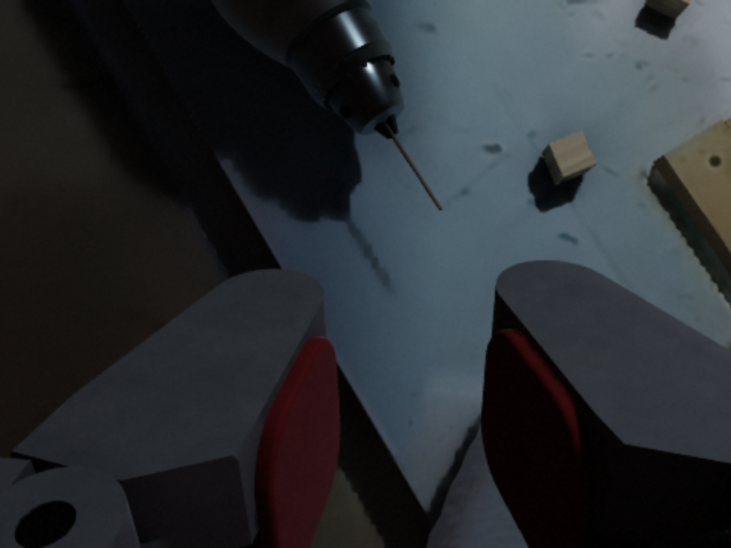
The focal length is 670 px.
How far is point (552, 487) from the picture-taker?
9.2 centimetres

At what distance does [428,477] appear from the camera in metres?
0.19

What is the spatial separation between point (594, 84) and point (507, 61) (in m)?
0.03

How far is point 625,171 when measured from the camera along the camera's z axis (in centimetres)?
19.3

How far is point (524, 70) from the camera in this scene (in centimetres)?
19.7

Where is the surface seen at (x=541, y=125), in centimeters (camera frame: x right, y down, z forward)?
(5.1, -4.3, 19.6)

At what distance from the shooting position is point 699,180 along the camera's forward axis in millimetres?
184

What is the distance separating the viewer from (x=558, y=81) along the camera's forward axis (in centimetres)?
19.6

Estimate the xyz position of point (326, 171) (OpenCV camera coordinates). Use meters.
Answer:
(-0.012, -0.031, 0.198)

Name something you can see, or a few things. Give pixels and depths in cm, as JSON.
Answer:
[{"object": "loose wooden block", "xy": [571, 152], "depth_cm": 18.4}]

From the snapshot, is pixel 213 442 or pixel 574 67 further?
pixel 574 67

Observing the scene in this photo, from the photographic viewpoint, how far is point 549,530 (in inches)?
3.73

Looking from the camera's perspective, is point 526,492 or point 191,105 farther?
point 191,105

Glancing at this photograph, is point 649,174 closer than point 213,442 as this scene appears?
No

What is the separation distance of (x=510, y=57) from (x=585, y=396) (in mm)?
139

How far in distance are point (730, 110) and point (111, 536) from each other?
0.20 meters

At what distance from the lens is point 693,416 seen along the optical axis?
0.08m
